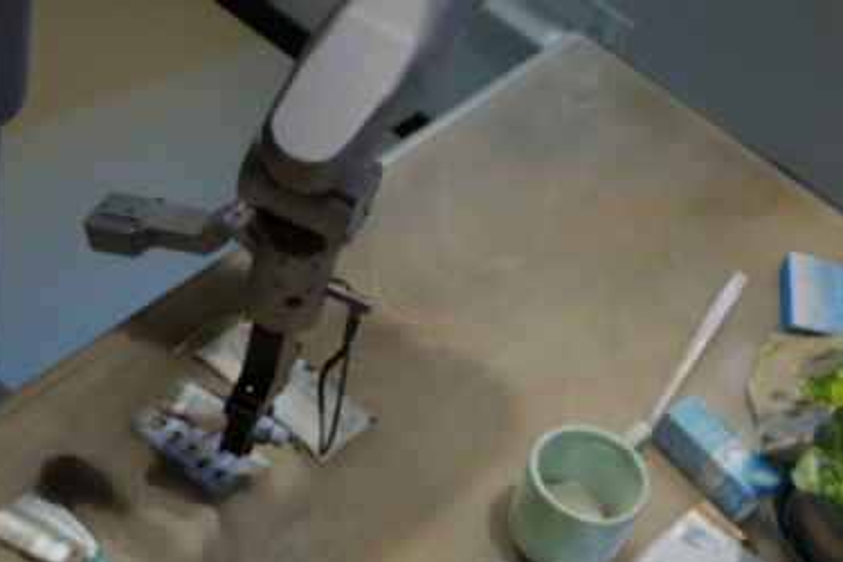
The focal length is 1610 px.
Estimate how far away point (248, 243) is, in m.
1.096
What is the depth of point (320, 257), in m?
1.079
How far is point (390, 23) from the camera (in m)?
1.028
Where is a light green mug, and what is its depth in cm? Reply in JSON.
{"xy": [585, 506], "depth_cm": 136.3}
